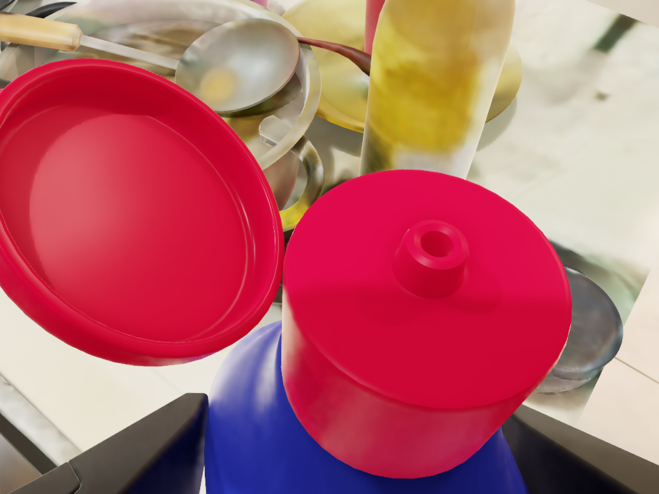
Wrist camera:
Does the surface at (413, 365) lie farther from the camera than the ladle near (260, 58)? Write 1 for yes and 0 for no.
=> 0
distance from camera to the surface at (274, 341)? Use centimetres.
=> 8.6 centimetres
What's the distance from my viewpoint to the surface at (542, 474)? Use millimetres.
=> 88 millimetres
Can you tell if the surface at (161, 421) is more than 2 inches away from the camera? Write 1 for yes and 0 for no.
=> 1
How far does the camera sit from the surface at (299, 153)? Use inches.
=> 14.3 inches
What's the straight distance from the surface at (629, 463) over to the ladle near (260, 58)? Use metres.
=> 0.382 metres
